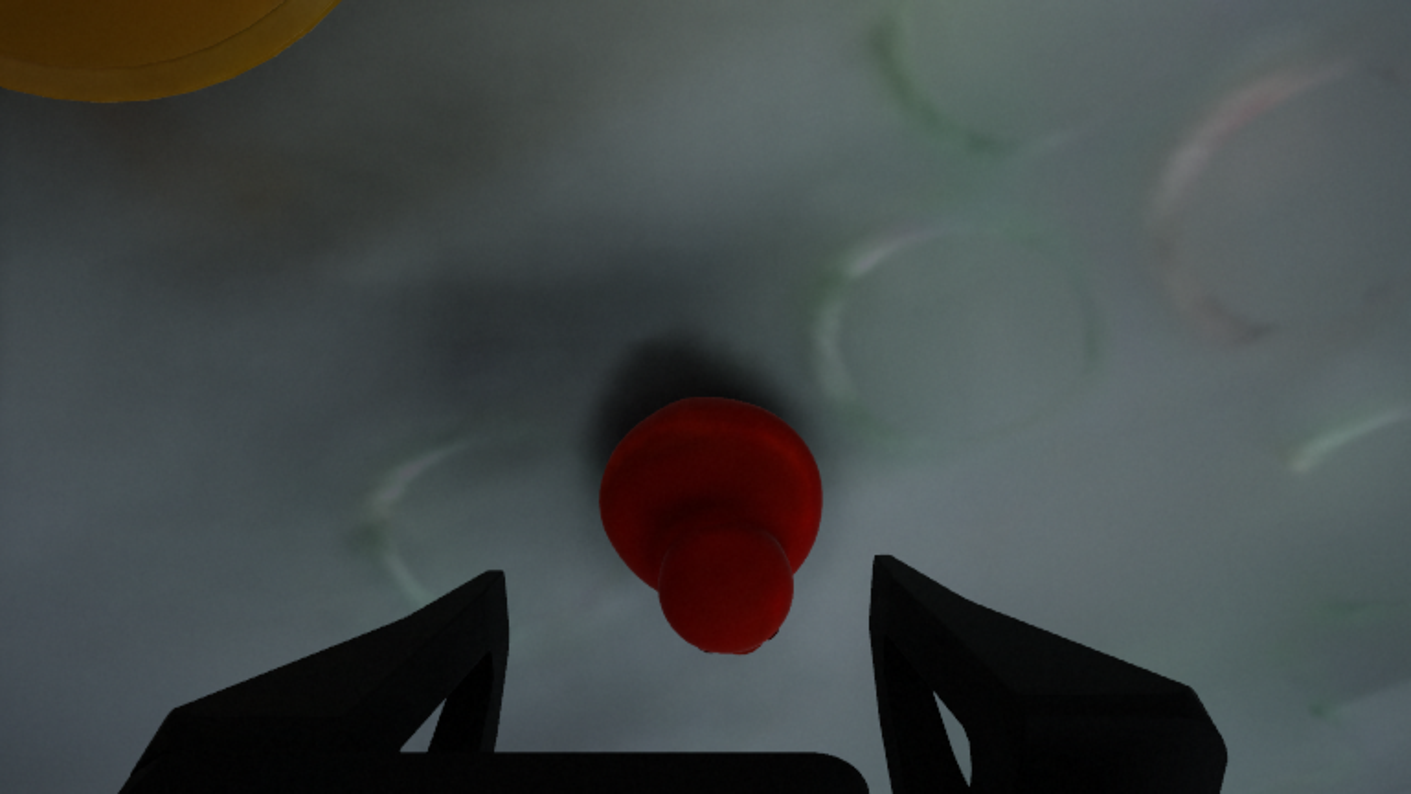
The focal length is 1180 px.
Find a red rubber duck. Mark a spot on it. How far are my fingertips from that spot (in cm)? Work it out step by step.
Where the fingertips would meet: pixel (688, 596), depth ≈ 19.3 cm
Red rubber duck: pixel (741, 530), depth ≈ 24.2 cm
Forward = object depth - fingertip depth = 24.2 - 19.3 = 4.9 cm
Right of the fingertips ≈ 1.0 cm
Down from the fingertips ≈ -0.5 cm
Straight-line distance = sqrt(forward^2 + right^2 + down^2) = sqrt(4.9^2 + 1.0^2 + (-0.5)^2) = 5.0 cm
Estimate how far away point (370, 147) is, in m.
0.237
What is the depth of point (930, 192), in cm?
24.2
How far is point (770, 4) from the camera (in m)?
0.226
